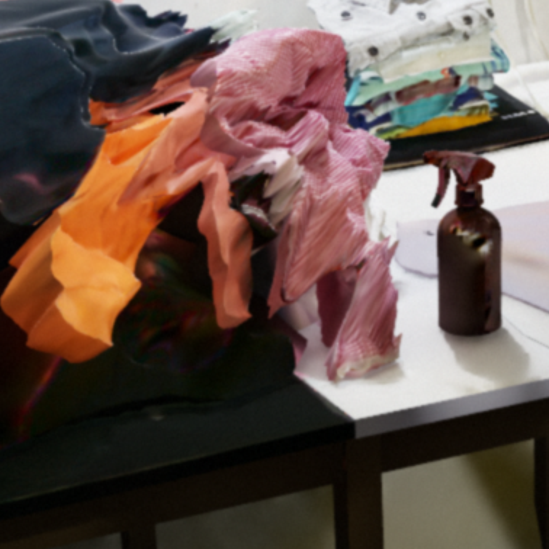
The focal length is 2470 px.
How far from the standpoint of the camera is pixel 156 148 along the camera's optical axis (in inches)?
106.60

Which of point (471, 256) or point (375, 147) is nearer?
point (471, 256)

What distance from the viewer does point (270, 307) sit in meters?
2.69

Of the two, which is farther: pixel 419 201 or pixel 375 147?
pixel 419 201

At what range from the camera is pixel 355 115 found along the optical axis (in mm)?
3245

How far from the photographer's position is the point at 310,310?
9.171ft

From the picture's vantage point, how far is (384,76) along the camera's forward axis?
3.21m

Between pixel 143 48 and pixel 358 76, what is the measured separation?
456 mm

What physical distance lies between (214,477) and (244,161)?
38.2 centimetres

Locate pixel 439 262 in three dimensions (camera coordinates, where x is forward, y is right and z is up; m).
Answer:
(2.719, 0.181, 0.014)

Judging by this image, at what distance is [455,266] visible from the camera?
2698 mm

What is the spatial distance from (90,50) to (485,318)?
540 mm

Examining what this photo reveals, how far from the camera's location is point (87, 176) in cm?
267.3

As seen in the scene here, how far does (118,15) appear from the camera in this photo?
113.19 inches

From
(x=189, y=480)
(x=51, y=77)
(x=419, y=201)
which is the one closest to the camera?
(x=189, y=480)

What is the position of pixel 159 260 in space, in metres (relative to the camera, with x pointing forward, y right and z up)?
(2.712, -0.127, 0.015)

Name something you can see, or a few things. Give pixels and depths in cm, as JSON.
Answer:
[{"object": "dark brown spray bottle", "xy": [464, 299], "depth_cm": 271.0}, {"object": "orange garment", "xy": [76, 308], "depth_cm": 254.4}, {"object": "pink gingham shirt", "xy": [283, 67], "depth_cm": 279.6}, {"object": "coral garment", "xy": [234, 275], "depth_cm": 266.1}]

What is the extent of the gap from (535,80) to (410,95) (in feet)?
1.16
